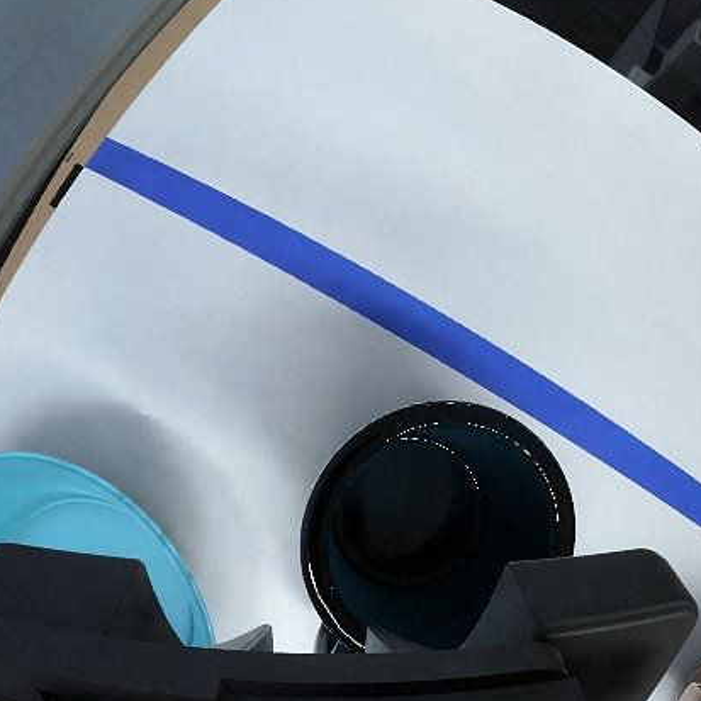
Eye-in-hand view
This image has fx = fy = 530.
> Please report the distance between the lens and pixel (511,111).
Maybe 30.8 cm.
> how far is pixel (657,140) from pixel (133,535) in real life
Just about 41.7 cm.
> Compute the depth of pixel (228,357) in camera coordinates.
27.5 cm from the camera.
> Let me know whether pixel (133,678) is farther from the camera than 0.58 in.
Yes
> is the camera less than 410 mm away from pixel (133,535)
Yes
